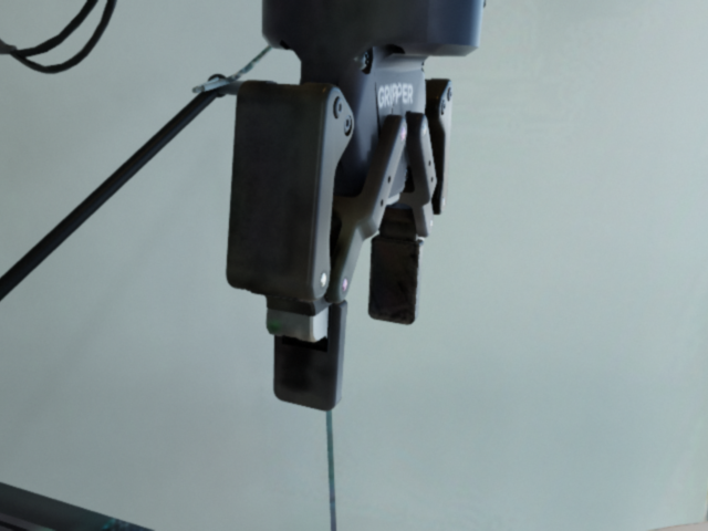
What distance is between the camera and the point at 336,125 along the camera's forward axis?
0.647ft

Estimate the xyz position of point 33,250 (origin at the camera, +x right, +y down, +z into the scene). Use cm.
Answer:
(-45.0, -2.1, 100.3)

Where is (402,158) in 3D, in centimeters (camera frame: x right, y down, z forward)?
(1.8, -3.9, 26.7)

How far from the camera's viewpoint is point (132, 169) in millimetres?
1074

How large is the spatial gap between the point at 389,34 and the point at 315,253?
0.235 feet

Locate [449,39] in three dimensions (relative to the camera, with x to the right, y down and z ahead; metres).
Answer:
(0.029, -0.070, 0.224)

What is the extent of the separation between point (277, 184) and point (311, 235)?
0.017 metres

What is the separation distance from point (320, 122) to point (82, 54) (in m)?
0.280

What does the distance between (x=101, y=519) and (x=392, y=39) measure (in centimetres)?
71.1

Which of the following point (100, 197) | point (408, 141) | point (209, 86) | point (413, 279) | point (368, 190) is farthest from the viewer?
point (100, 197)

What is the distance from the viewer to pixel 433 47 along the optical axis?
0.223 m

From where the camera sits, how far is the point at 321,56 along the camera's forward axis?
220 mm

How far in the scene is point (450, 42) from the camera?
8.85 inches

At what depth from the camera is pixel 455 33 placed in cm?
22.6

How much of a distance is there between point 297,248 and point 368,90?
61mm

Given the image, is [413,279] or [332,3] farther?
[413,279]

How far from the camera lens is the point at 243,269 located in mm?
202

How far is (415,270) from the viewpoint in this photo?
312mm

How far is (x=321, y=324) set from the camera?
222 mm

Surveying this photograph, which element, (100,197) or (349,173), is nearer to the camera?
(349,173)

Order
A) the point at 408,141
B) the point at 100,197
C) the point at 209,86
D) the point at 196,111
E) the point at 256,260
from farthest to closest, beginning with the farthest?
the point at 196,111 → the point at 100,197 → the point at 209,86 → the point at 408,141 → the point at 256,260
